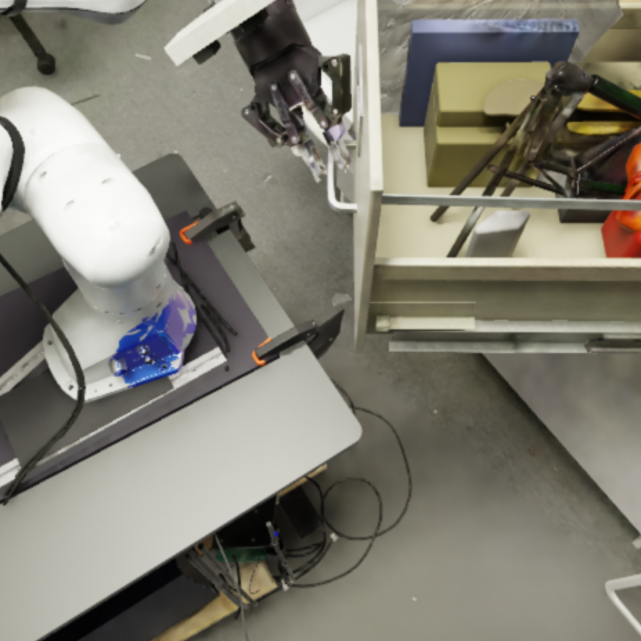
**The grey block near <485, 240> is less than 32cm from camera, true? Reply YES or NO.**
NO.

**depth of the office chair near <47, 67>
Give it in cm. No need to be exact.**
231cm.

**Which is further off, the point at <446, 241> or the dark rod near <561, 85>?**
The point at <446, 241>.

**Need depth of the point at <40, 378> from the camera. Give it in cm. No need to be exact.**
98cm.

**Where along the depth axis is the point at <186, 413>, counting from the camera? Give it in cm. No need to be exact.**
100cm.

**What's the range from the camera to the point at <188, 252>? Give it in cm. No need to be exact.**
111cm.

